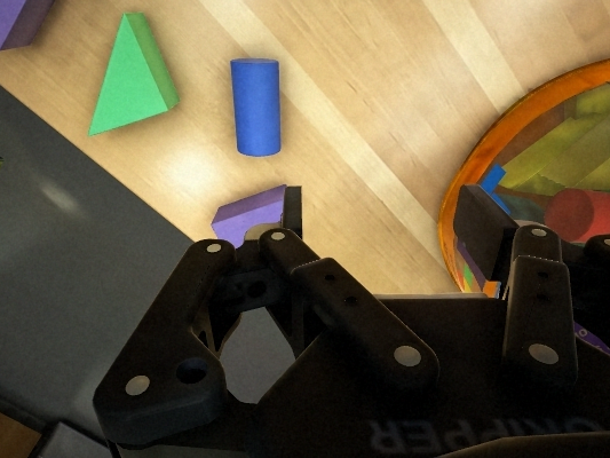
1. How distant is the green triangle at x=128, y=69 from the blue cylinder at x=258, y=129? No need to be exact. Reply in plain English.
I get 4 inches.
2. The blue cylinder at x=258, y=129 — depth? No need to be exact. Reply in plain English.
Close to 13 inches.
3. Quick one: the green triangle at x=128, y=69 nearer the lens than point x=260, y=442?
nope
4. Please report the distance between the lens and point x=403, y=266. No need to be exact. Reply in plain English.
The depth is 17 inches.
5. Point x=115, y=22 vs point x=450, y=235: is the first one nearer the camera?
yep
6. Point x=403, y=266 from point x=234, y=281, distance? No need to be exact. Reply in plain English.
14 inches
